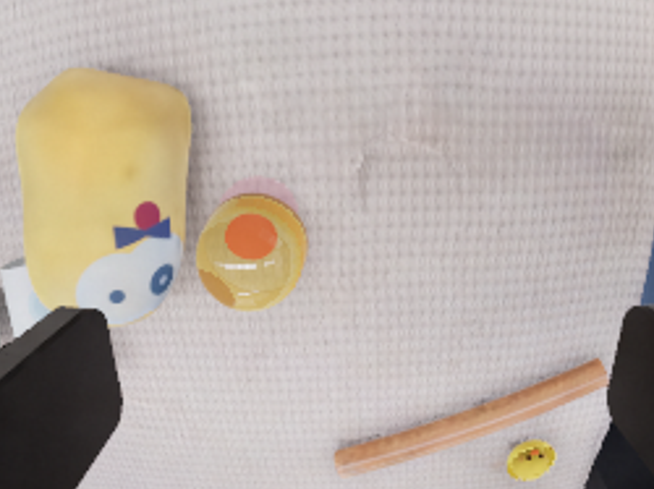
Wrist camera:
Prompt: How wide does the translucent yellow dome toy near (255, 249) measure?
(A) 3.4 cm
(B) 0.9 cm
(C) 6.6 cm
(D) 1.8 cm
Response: C

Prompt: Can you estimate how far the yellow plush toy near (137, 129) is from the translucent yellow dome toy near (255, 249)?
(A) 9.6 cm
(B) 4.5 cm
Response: A

